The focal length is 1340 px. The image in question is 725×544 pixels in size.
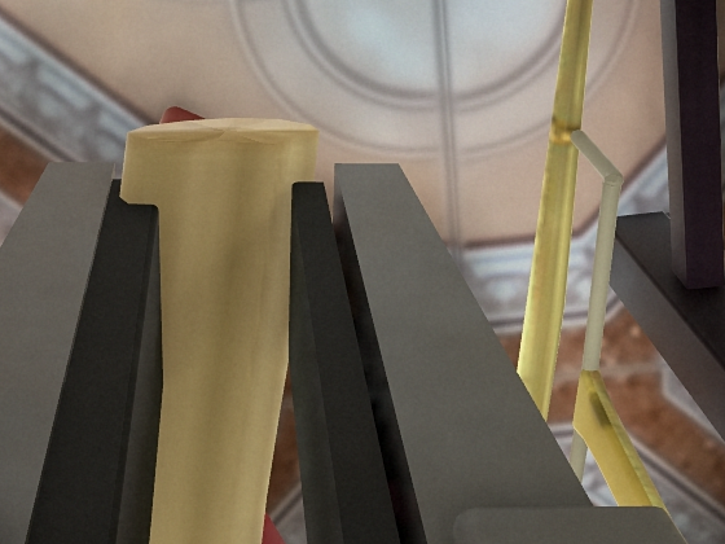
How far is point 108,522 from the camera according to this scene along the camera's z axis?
0.047 meters

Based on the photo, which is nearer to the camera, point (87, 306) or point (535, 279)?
point (87, 306)

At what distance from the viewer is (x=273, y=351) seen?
0.088 meters

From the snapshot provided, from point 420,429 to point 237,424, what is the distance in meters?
0.034

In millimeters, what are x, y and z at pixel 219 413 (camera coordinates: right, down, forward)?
(-9, 9, 85)

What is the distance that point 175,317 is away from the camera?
8.1cm

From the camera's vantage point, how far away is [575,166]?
29.9 centimetres

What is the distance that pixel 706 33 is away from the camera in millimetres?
521

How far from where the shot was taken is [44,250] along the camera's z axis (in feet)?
0.227

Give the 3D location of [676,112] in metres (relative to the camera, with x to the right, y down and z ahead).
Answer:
(0.125, -0.063, 0.537)

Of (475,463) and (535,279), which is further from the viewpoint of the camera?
(535,279)

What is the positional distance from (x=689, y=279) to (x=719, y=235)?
0.072 feet

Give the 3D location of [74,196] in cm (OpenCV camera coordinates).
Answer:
(-1.7, -0.4, 7.7)

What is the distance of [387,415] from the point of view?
57mm

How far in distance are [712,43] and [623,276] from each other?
136 mm

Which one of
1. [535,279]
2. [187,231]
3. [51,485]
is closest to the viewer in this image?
[51,485]

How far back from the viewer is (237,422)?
8.6 cm

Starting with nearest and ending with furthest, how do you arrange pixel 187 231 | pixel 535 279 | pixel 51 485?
pixel 51 485
pixel 187 231
pixel 535 279

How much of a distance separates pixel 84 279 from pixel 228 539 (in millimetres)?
31

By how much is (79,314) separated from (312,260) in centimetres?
1.4

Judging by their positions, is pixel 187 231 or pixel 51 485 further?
pixel 187 231

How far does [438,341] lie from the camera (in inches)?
2.40
